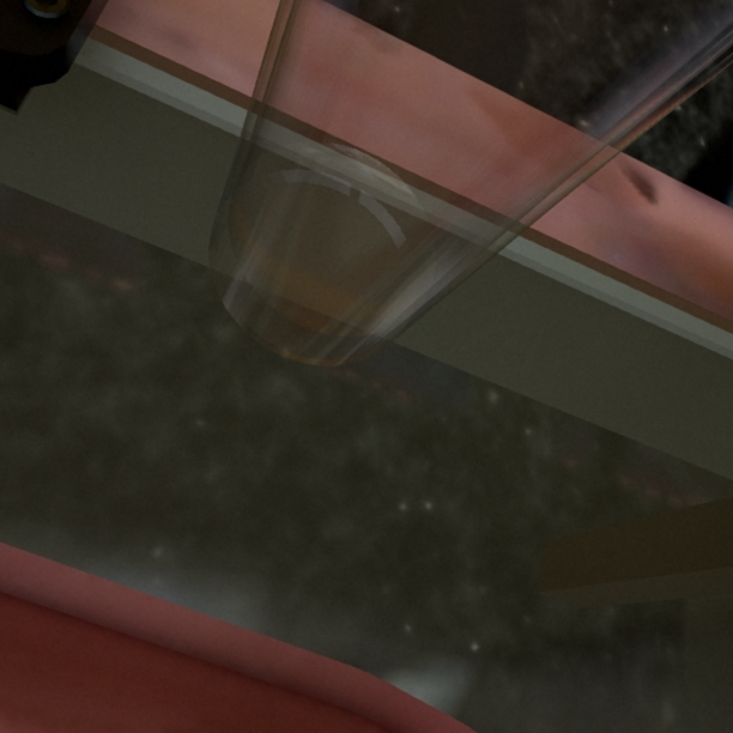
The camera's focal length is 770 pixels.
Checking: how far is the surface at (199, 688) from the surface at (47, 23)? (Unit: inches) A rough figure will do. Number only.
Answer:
5
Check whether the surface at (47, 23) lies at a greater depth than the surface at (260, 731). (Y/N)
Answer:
Y.
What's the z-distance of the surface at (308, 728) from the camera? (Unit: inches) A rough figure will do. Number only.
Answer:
6
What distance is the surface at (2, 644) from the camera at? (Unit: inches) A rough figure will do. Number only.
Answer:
5
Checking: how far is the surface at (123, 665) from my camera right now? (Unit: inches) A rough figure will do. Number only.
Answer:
5
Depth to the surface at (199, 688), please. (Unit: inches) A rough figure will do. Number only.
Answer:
5
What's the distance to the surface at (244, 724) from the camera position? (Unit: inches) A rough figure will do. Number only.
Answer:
5
